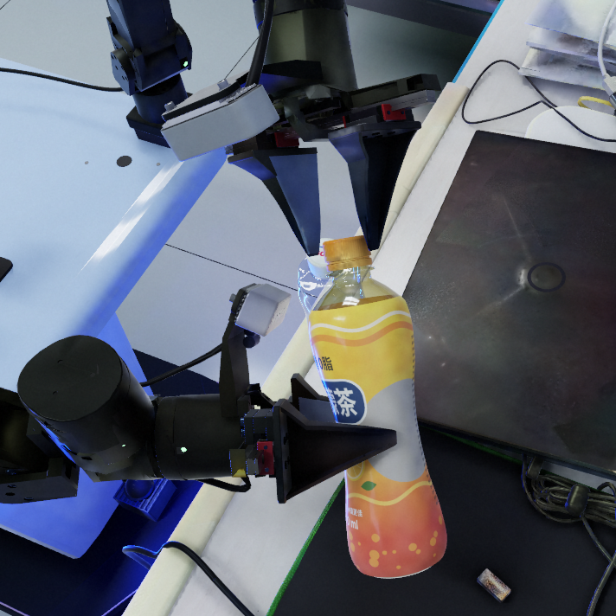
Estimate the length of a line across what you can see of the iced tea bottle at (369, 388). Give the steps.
Physical span ≈ 20.5 cm
Edges: (350, 268), (401, 576)
Span in pixels = √((401 − 350)² + (576 − 268)²) = 312 px
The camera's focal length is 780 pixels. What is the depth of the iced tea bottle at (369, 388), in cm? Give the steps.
Distance = focal length × physical span ÷ span in pixels = 780 × 20.5 ÷ 312 = 51.2 cm
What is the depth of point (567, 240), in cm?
75.6
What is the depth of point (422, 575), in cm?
62.3
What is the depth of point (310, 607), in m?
0.613
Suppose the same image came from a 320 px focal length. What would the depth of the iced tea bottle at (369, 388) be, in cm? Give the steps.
Distance = focal length × physical span ÷ span in pixels = 320 × 20.5 ÷ 312 = 21.0 cm
